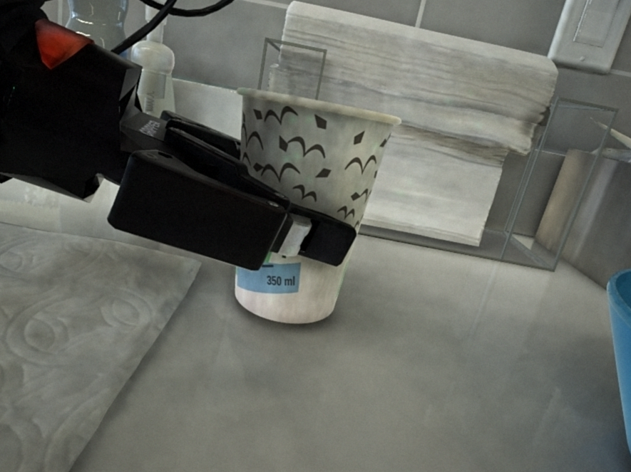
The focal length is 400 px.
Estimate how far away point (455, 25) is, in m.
0.439
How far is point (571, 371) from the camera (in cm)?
22.3
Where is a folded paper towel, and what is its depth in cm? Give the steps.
Location: (402, 31)
Edge pixels: (288, 6), (556, 66)
Apparent span = √((556 − 288)² + (66 − 6)²) = 275 px
True span ≈ 23.4 cm
Depth = focal length × true span ÷ apparent span = 400 × 23.4 ÷ 275 = 34.0 cm
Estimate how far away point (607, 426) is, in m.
0.185
